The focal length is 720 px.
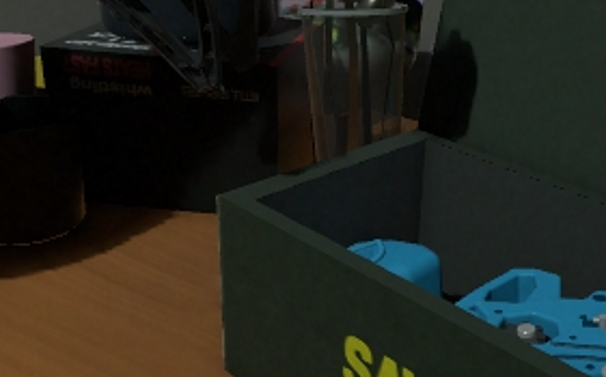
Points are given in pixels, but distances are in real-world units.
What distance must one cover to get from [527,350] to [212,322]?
0.28 metres

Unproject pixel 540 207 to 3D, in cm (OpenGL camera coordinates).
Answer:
(15.1, -1.3, -44.3)

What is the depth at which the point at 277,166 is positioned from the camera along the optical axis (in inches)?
24.85

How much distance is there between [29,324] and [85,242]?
0.361ft

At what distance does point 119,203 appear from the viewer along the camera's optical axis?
68.2 cm

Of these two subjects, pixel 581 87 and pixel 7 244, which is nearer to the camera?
pixel 581 87

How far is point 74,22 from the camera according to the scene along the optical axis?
2.07 metres

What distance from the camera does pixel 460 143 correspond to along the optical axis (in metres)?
0.49

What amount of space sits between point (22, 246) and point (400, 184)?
310 mm

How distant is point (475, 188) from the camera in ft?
1.57

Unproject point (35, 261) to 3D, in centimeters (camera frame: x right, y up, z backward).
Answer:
(-19.7, -5.4, -59.7)

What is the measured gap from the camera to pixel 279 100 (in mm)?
612

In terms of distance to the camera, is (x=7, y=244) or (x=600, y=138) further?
(x=7, y=244)

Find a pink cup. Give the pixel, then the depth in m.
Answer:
(3, 76), 0.640 m

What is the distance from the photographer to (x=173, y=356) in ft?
1.60

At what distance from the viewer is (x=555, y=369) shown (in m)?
0.28

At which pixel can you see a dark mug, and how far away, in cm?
(3,158), 58.0 cm

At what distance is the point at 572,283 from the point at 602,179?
70mm
